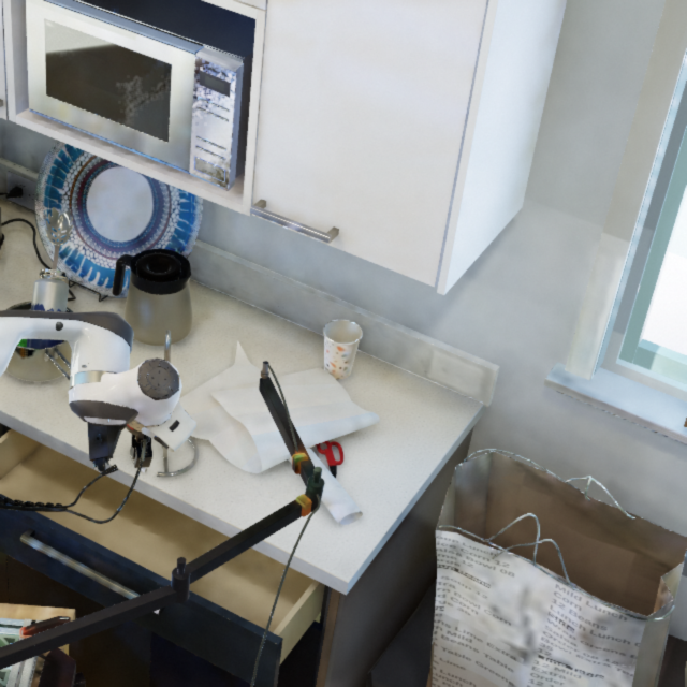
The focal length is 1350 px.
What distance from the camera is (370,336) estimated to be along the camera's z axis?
3070 mm

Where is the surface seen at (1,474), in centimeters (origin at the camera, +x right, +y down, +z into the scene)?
(-73.0, 28.1, 289.1)

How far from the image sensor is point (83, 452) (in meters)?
2.75

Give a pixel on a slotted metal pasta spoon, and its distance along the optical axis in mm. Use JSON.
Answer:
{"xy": [57, 221], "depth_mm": 3015}

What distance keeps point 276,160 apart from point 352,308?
0.64 meters

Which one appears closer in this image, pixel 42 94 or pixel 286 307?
pixel 42 94

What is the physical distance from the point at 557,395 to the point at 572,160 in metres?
0.56

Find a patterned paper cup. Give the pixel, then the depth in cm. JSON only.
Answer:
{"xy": [337, 359], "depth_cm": 297.6}

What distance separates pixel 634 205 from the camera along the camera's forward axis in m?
2.59

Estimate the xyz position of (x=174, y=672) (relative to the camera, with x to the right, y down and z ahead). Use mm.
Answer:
(-376, 732, 3016)

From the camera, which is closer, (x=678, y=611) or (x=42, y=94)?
(x=42, y=94)

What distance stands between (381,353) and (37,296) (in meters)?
0.78

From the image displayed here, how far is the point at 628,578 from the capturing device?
273.7 cm

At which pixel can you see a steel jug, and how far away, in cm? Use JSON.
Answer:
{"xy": [167, 307], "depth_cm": 298.1}

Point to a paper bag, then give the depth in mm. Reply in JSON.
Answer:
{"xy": [589, 612], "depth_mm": 2479}

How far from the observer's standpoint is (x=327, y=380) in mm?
2983

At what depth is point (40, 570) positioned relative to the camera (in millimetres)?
2717

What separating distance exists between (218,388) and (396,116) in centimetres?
87.3

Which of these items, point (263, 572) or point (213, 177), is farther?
point (263, 572)

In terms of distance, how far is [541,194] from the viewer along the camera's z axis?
8.860ft

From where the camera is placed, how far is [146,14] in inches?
100.68
